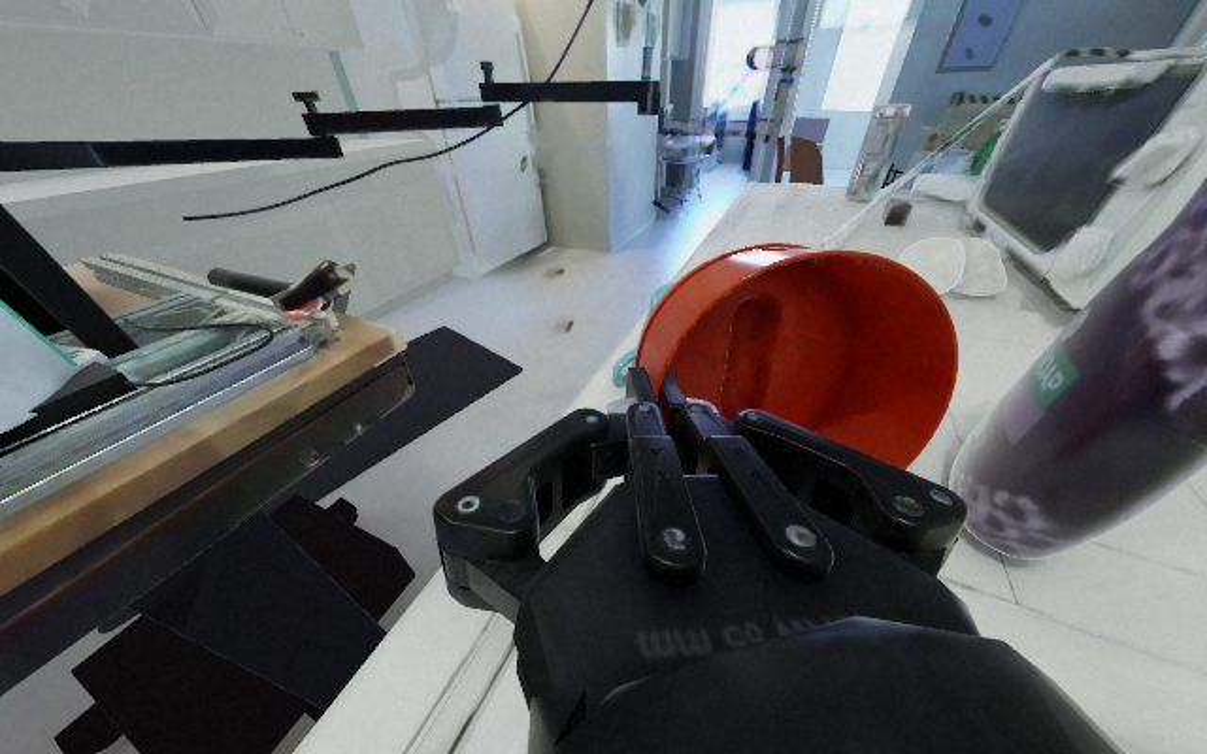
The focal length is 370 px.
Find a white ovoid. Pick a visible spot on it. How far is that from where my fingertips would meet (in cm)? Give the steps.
Where the fingertips would meet: pixel (648, 386), depth ≈ 17.1 cm
White ovoid: pixel (962, 270), depth ≈ 37.6 cm
Forward = object depth - fingertip depth = 37.6 - 17.1 = 20.5 cm
Right of the fingertips ≈ 34.6 cm
Down from the fingertips ≈ -11.3 cm
Total distance = √(forward² + right² + down²) = √(20.5² + 34.6² + (-11.3)²) = 41.8 cm
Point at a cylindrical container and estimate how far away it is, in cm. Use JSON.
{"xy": [881, 115], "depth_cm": 65.8}
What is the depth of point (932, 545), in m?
0.084
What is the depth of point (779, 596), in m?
0.067
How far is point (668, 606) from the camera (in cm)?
6.5
